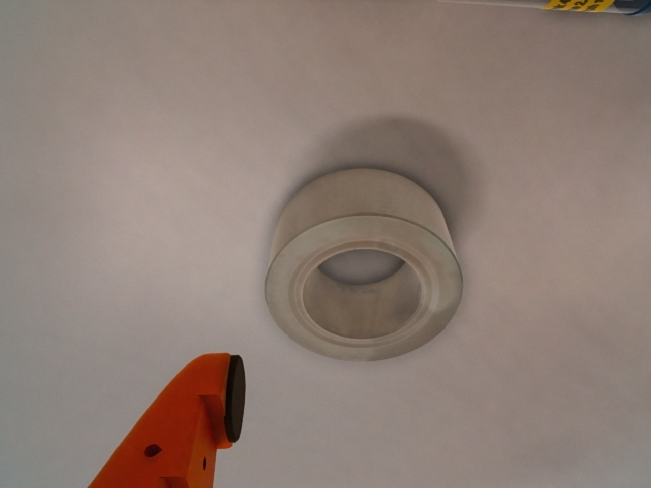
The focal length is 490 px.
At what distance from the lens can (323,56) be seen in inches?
3.79

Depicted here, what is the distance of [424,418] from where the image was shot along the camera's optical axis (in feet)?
0.540

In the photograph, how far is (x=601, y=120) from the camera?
0.338ft

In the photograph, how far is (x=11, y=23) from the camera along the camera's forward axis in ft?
0.307

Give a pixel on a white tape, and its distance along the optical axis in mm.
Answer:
(313,218), 98 mm

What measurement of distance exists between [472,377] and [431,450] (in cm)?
4.1

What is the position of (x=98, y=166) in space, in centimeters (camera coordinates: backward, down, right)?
(-11.1, -1.8, -5.1)

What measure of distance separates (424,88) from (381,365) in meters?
0.085

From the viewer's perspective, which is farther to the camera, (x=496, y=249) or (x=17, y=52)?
(x=496, y=249)

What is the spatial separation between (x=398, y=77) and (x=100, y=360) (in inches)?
4.71

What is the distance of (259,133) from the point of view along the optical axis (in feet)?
0.347

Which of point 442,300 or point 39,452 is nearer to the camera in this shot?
point 442,300

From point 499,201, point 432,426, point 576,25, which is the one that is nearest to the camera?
point 576,25

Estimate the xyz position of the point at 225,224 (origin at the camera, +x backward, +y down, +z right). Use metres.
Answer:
(-0.120, -0.005, -0.025)

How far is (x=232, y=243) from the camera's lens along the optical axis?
123 mm

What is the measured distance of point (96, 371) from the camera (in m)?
0.153

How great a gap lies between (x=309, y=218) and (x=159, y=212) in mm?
41

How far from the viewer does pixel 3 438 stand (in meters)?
0.176
